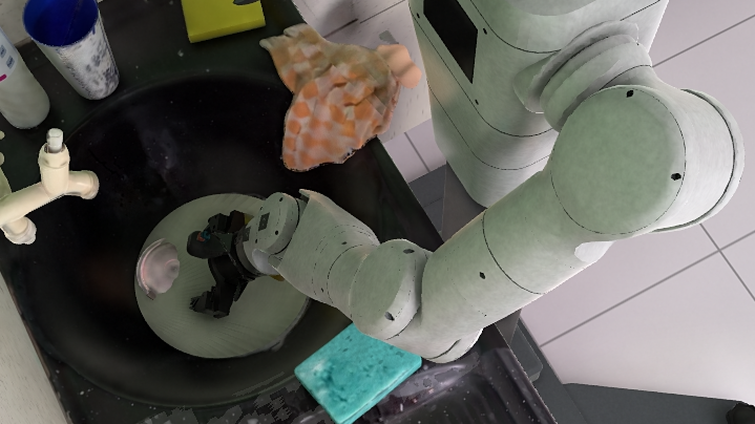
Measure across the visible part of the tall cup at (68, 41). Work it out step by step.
Physical span: about 8.2 cm
Edge pixels: (42, 50), (104, 31)
Span in the image = sqrt((104 - 42)^2 + (50 - 31)^2) = 65 px
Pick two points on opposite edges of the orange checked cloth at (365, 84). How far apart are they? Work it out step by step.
Physical span: about 18.3 cm
Edge pixels: (292, 99), (421, 73)
Span in the image = sqrt((421 - 292)^2 + (99 - 73)^2) = 132 px
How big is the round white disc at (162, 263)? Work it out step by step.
Physical span: about 6.9 cm
Edge pixels: (138, 282), (177, 253)
Span in the image = sqrt((177 - 138)^2 + (282 - 253)^2) = 49 px
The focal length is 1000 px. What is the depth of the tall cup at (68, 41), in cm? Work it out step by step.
Distance = focal length * physical span / span in the image = 1000 * 8.2 / 65 = 126.2 cm
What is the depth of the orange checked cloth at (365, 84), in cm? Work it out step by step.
Distance = focal length * physical span / span in the image = 1000 * 18.3 / 132 = 138.6 cm
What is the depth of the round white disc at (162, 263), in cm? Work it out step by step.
Distance = focal length * physical span / span in the image = 1000 * 6.9 / 49 = 140.8 cm
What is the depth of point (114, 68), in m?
1.340
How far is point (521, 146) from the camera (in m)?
0.944
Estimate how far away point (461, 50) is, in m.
0.881
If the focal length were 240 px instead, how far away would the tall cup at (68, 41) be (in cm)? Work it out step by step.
Distance = focal length * physical span / span in the image = 240 * 8.2 / 65 = 30.3 cm
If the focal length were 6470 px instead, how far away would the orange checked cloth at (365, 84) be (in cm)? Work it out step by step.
Distance = focal length * physical span / span in the image = 6470 * 18.3 / 132 = 897.0 cm
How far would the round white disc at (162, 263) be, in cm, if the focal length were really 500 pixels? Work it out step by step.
Distance = focal length * physical span / span in the image = 500 * 6.9 / 49 = 70.4 cm
